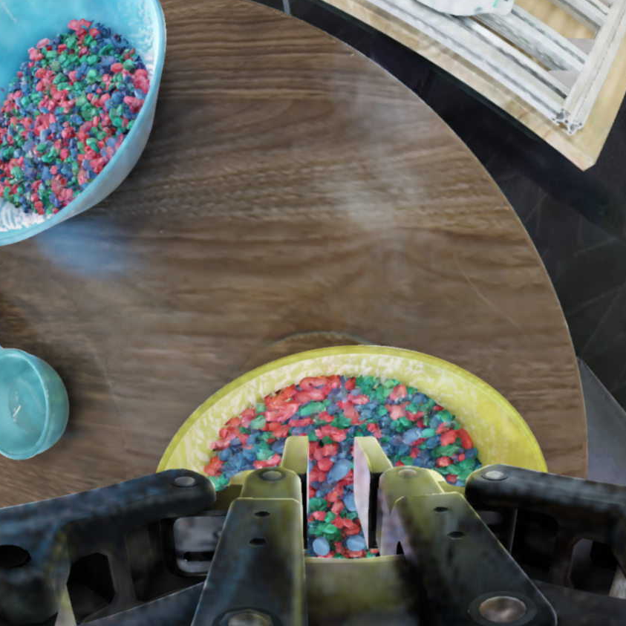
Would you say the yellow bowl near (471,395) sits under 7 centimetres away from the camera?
No.
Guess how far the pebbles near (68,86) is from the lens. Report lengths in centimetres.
22.0 centimetres.
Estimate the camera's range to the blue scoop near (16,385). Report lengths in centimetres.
23.3 centimetres.
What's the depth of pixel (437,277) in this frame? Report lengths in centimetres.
23.5 centimetres.
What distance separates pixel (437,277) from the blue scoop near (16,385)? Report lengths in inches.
10.2 inches.
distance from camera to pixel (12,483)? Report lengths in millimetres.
240 millimetres.
